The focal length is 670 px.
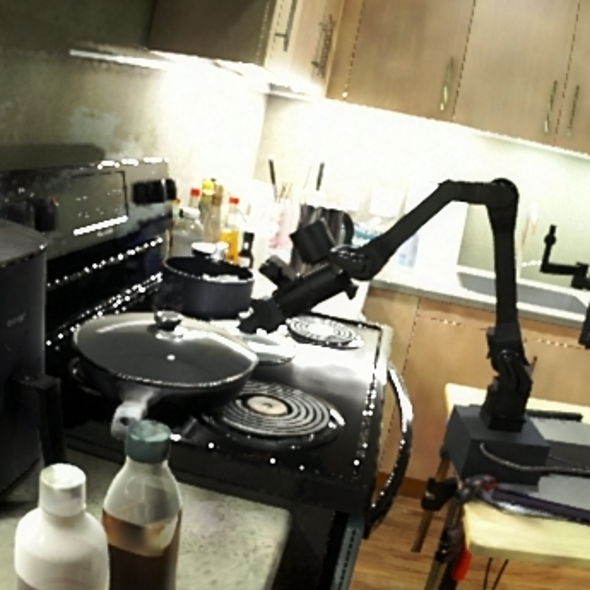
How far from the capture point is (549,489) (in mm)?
1036

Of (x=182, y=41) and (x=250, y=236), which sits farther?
(x=250, y=236)

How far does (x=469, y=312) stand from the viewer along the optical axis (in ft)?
7.56

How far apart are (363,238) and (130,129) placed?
125.4 cm

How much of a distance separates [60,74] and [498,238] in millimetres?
834

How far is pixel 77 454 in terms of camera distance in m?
0.86

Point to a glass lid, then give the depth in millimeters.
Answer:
[195, 361], 891 millimeters

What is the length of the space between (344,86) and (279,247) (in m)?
0.67

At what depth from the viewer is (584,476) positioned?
1085 mm

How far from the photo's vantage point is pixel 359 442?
3.105 feet

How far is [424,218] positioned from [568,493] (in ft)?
1.72

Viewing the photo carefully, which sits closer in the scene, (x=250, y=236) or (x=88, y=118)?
(x=88, y=118)

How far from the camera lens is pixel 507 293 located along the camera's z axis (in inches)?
40.43

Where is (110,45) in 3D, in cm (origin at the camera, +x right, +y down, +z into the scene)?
(-39.6, -51.7, 130.5)

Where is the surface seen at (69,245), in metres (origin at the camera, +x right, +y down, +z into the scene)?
(-0.374, -0.077, 1.065)

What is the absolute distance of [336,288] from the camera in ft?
3.63

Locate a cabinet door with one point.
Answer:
(399,2)

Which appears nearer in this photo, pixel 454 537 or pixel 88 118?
pixel 454 537

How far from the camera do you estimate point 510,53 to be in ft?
7.68
